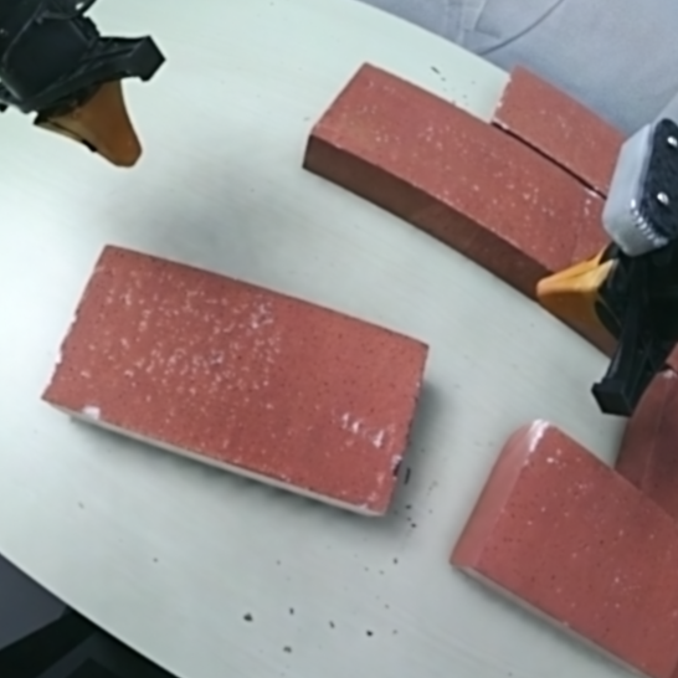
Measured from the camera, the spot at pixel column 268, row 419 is 31.6 cm away.
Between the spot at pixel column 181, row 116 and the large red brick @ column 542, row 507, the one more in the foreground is the large red brick @ column 542, row 507.
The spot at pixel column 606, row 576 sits 32.8 cm from the camera.
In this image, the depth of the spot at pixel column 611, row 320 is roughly 28.6 cm.
